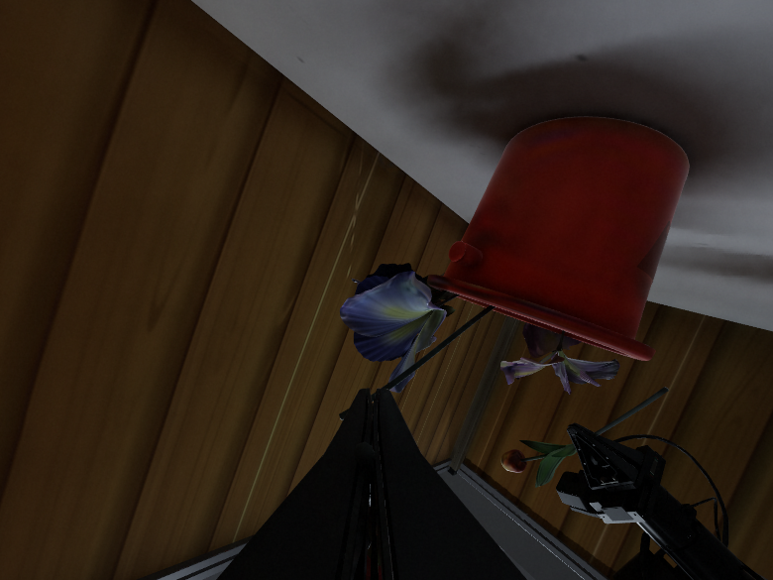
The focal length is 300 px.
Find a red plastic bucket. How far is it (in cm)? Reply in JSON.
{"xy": [594, 277], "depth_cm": 21.1}
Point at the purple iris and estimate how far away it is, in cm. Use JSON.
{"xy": [577, 370], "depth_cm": 35.0}
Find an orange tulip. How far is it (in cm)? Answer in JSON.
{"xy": [555, 456], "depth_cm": 46.4}
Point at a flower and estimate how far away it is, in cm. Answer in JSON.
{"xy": [424, 361], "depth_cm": 20.4}
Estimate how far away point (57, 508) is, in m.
0.329
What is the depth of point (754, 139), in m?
0.195
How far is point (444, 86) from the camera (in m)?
0.254
